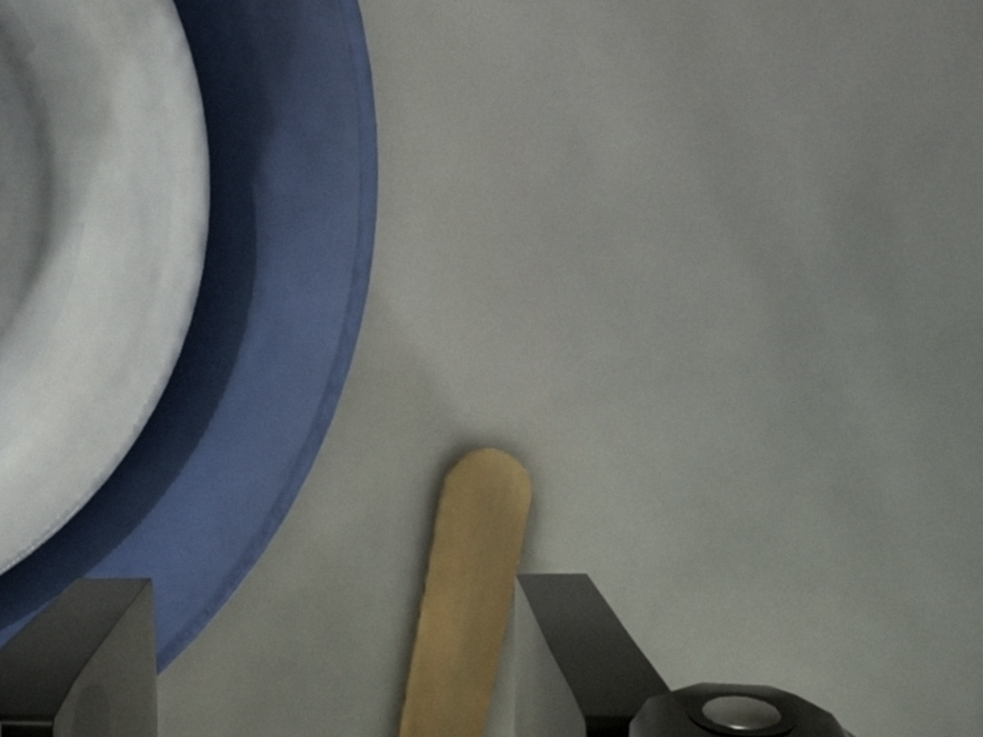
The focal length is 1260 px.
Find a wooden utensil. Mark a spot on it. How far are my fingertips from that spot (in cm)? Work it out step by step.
Where the fingertips would meet: pixel (333, 683), depth ≈ 11.7 cm
Wooden utensil: pixel (473, 645), depth ≈ 23.7 cm
Ahead = object depth − fingertip depth = 23.7 − 11.7 = 12.0 cm
Right of the fingertips ≈ 2.4 cm
Down from the fingertips ≈ 2.2 cm
Total distance = √(ahead² + right² + down²) = √(12.0² + 2.4² + 2.2²) = 12.4 cm
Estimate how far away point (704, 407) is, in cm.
24.1
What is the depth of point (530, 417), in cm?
23.5
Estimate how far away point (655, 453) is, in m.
0.24
